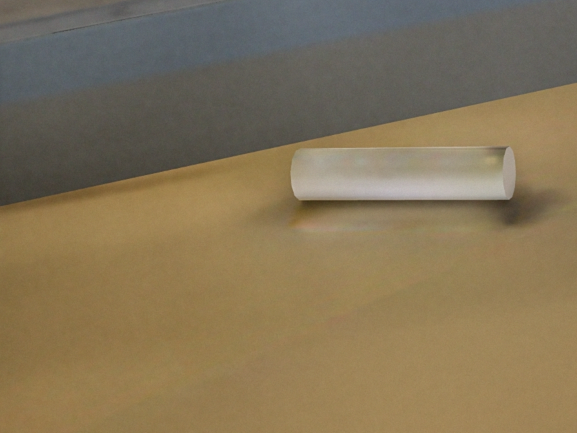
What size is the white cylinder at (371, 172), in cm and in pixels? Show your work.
Actual size ≈ 6.0 cm
Endpoints: (290, 173), (515, 172)
Size in the image = sqrt((515 - 290)^2 + (173 - 172)^2) = 225 px
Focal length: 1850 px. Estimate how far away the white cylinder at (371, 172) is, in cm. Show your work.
Depth = focal length * actual size / size in the image = 1850 * 6.0 / 225 = 49.3 cm
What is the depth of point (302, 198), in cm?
49.9
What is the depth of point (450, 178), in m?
0.480
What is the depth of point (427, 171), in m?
0.482
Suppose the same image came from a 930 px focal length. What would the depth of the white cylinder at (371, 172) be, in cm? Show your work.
Depth = focal length * actual size / size in the image = 930 * 6.0 / 225 = 24.8 cm
